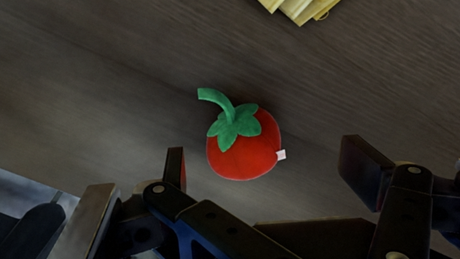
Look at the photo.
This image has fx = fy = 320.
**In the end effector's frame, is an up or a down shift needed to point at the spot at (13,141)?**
In gripper coordinates, the vertical direction toward the spot at (13,141) is down.

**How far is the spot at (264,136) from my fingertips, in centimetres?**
Measured from the fingertips, the spot at (264,136) is 3.8 centimeters away.

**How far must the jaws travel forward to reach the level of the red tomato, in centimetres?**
To be level with the red tomato, the gripper must still advance 3.3 centimeters.

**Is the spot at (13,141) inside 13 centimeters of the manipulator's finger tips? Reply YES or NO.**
NO.

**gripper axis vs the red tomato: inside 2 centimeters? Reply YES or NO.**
YES.

